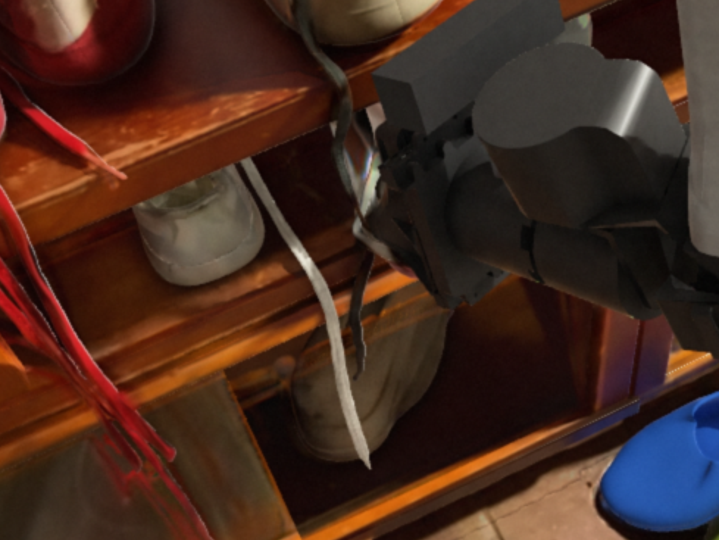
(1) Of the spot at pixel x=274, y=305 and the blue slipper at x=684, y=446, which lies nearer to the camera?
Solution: spot at pixel x=274, y=305
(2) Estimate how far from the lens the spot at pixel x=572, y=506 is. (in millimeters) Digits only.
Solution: 1168
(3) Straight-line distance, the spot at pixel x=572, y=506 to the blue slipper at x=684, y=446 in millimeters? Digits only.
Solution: 121
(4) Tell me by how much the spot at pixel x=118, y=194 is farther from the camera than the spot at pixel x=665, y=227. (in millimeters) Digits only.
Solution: 122
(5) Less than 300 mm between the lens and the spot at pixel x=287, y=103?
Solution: no
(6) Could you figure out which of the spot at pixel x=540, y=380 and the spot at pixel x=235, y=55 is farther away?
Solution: spot at pixel x=540, y=380
